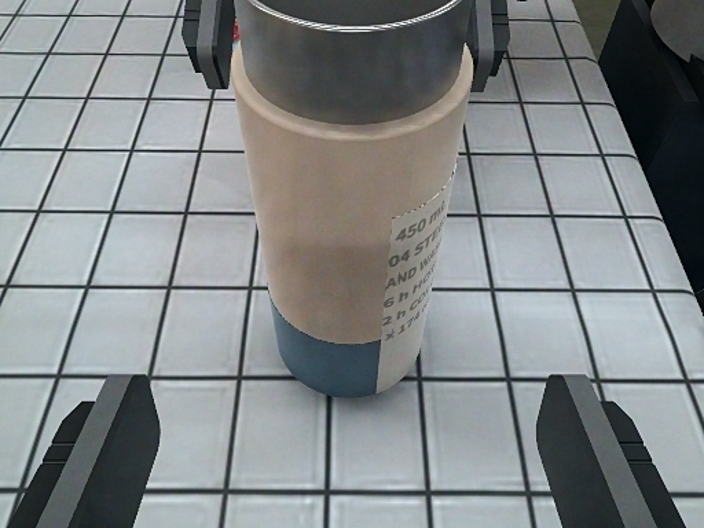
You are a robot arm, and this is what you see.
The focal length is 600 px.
Straight-line distance, point [369, 135] to the beige canister at [329, 149]: 10 mm.
Seen from the camera, the beige canister at [329, 149] lies at a depth of 143 mm.
The camera is separated from point [586, 161] by 341 mm.
From the lens, point [46, 171] is about 332 mm away.
